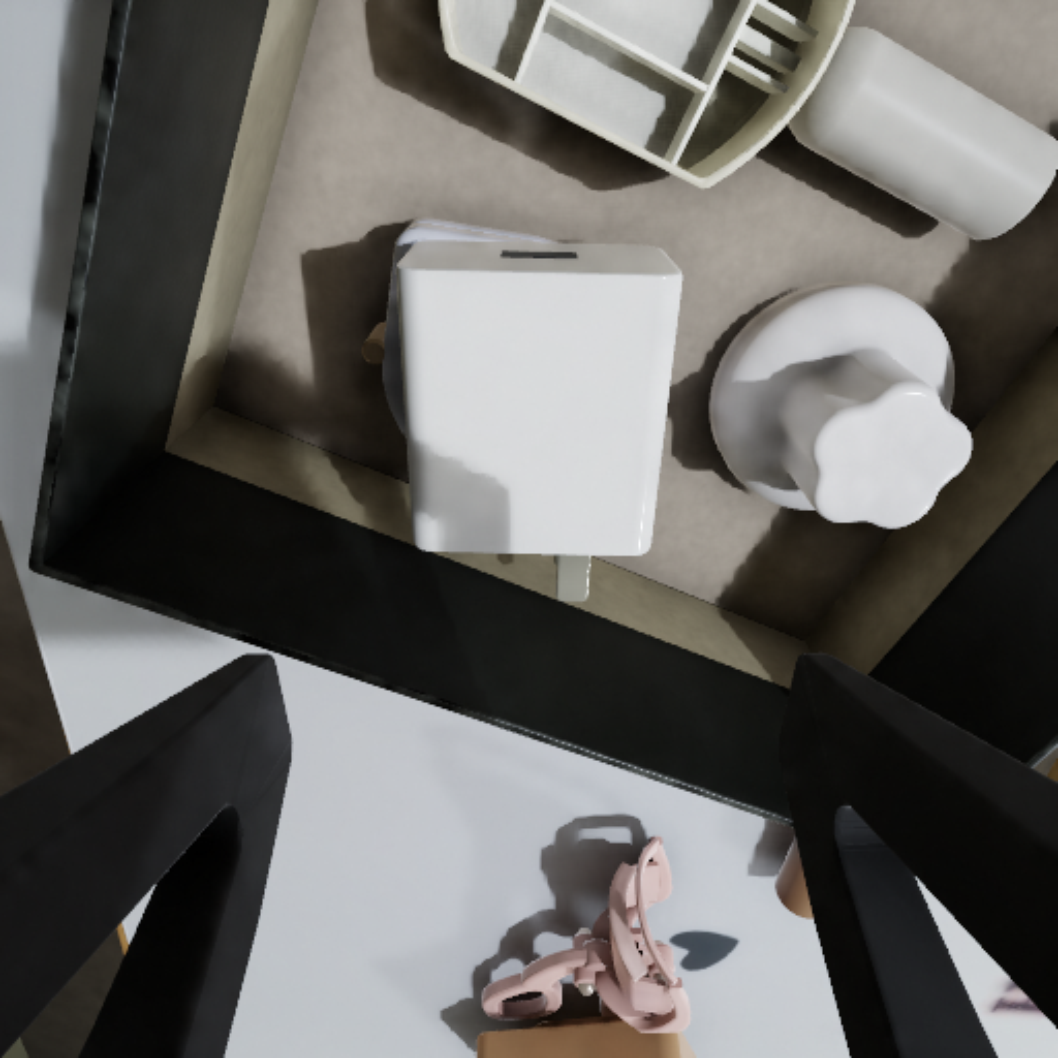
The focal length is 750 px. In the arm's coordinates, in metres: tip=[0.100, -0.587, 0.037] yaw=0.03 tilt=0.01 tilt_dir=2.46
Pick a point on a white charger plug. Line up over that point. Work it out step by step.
White charger plug: at (534, 344)
Going straight down, the gripper lands at: (535, 479)
Error right in the picture: about 0.000 m
Error up in the picture: about 0.023 m
Picture right, in the arm's axes = (cos(yaw), sin(yaw)) = (cos(0.03), sin(0.03)) = (1.000, 0.030)
Picture up, in the arm's axes = (-sin(yaw), cos(yaw)) = (-0.030, 1.000)
Move = error right * picture right + error up * picture up = 0.000 * (1.000, 0.030) + 0.023 * (-0.030, 1.000) = (-0.001, 0.023) m
Goal = tip + move = (0.100, -0.587) + (-0.001, 0.023) = (0.099, -0.564) m
Length of the move = sqrt((-0.001)^2 + 0.023^2) = 0.023 m
Already lined up (within 0.02 m)? 0.023 >= 0.02, so no
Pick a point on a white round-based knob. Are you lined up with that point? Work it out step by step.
White round-based knob: at (848, 381)
Going straight down, the gripper lands at: (535, 479)
Error right in the picture: about 0.057 m
Error up in the picture: about 0.011 m
Picture right, in the arm's axes = (cos(yaw), sin(yaw)) = (cos(0.03), sin(0.03)) = (1.000, 0.030)
Picture up, in the arm's axes = (-sin(yaw), cos(yaw)) = (-0.030, 1.000)
Move = error right * picture right + error up * picture up = 0.057 * (1.000, 0.030) + 0.011 * (-0.030, 1.000) = (0.057, 0.013) m
Goal = tip + move = (0.100, -0.587) + (0.057, 0.013) = (0.157, -0.574) m
Length of the move = sqrt(0.057^2 + 0.013^2) = 0.058 m
Lined up (within 0.02 m)? 0.058 >= 0.02, so no
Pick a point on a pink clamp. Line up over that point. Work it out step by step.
Pink clamp: at (594, 966)
Going straight down, the gripper lands at: (535, 479)
Error right in the picture: about 0.020 m
Error up in the picture: about -0.183 m
Picture right, in the arm's axes = (cos(yaw), sin(yaw)) = (cos(0.03), sin(0.03)) = (1.000, 0.030)
Picture up, in the arm's axes = (-sin(yaw), cos(yaw)) = (-0.030, 1.000)
Move = error right * picture right + error up * picture up = 0.020 * (1.000, 0.030) + (-0.183) * (-0.030, 1.000) = (0.025, -0.182) m
Goal = tip + move = (0.100, -0.587) + (0.025, -0.182) = (0.125, -0.769) m
Length of the move = sqrt(0.025^2 + (-0.182)^2) = 0.184 m
Already lined up (within 0.02 m)? 0.184 >= 0.02, so no
